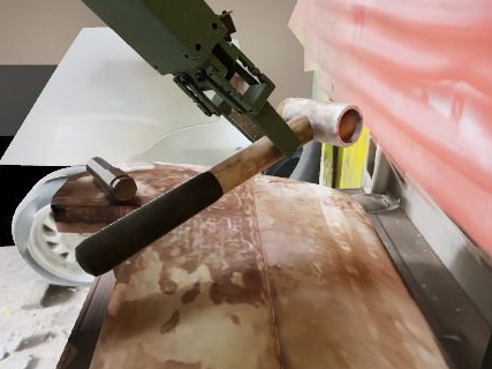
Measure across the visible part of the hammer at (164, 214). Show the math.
Actual size ≈ 21.1 cm
Endpoints: (79, 265), (276, 147)
Size in pixels = √((276 − 79)² + (265 − 147)²) = 230 px
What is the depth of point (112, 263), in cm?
32.5
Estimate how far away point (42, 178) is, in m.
1.554
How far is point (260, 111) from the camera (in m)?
0.376
